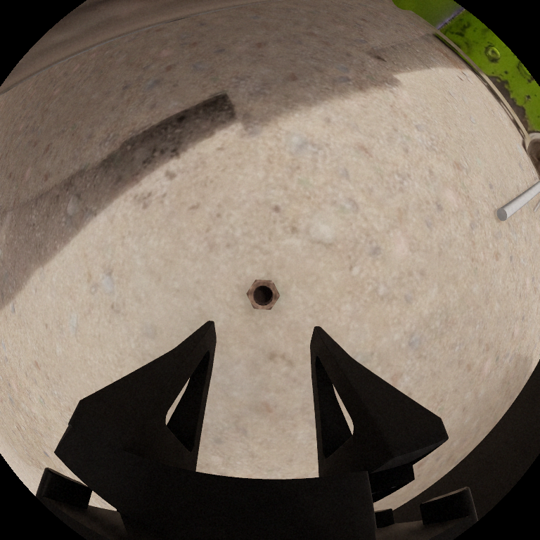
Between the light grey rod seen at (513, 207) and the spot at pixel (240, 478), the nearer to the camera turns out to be the spot at pixel (240, 478).
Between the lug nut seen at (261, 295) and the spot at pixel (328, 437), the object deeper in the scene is the lug nut seen at (261, 295).
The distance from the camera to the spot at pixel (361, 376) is 6.2 cm.
